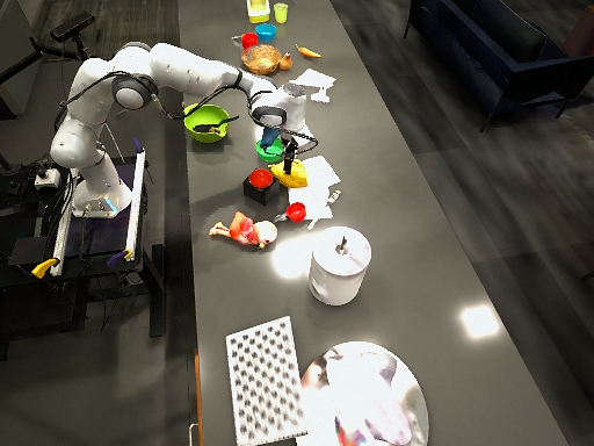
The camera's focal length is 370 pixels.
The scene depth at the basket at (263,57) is 6.6 feet.
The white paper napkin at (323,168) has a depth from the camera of 5.1 feet.
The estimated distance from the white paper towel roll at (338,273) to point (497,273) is 5.8 feet.
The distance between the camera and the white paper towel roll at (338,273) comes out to 3.4 feet.
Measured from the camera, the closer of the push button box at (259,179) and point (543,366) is the push button box at (259,179).
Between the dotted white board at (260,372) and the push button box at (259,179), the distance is 2.2 feet.
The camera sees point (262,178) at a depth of 4.5 feet.
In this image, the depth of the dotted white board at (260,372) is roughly 3.4 feet.
